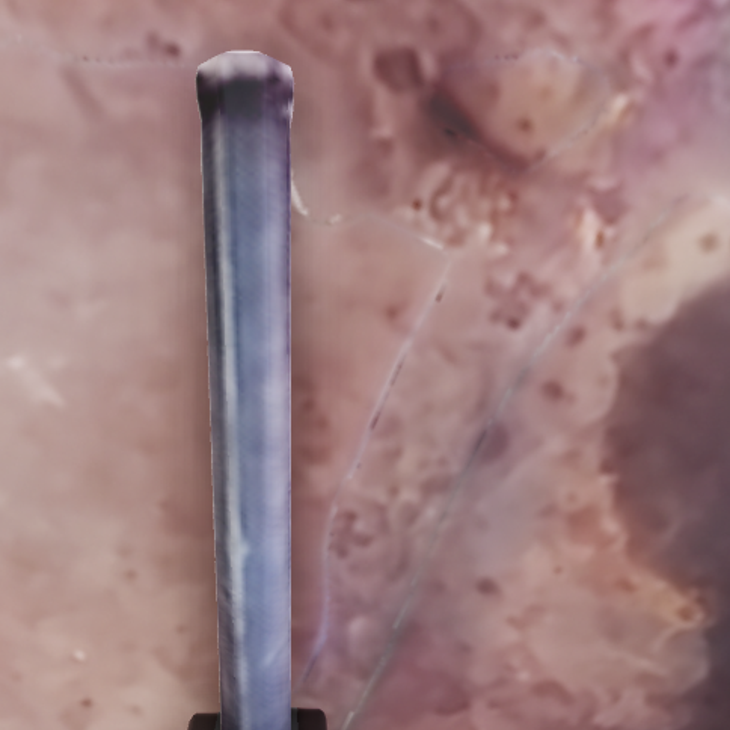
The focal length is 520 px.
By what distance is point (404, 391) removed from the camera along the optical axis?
9.9cm

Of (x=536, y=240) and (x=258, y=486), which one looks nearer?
(x=258, y=486)

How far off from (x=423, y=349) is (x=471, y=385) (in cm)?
1.2

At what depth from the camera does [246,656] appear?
2.83 inches

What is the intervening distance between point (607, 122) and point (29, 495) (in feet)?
0.41

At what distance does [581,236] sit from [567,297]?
1.1 centimetres

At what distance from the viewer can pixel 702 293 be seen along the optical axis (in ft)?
0.34

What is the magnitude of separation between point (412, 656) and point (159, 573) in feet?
0.18

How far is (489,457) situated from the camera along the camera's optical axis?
0.337ft

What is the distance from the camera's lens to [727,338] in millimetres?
107

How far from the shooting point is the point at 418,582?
4.06 inches

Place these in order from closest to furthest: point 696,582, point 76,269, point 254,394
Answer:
point 254,394
point 76,269
point 696,582

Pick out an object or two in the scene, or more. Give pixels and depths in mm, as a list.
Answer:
- blue-grey metal rod (258, 435): 69 mm

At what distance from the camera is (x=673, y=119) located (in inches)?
3.99

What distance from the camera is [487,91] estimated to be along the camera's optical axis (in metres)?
0.10

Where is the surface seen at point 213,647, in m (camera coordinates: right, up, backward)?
(-0.032, -0.060, -0.098)

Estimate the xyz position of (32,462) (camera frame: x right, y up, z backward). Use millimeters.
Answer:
(-65, -19, -90)
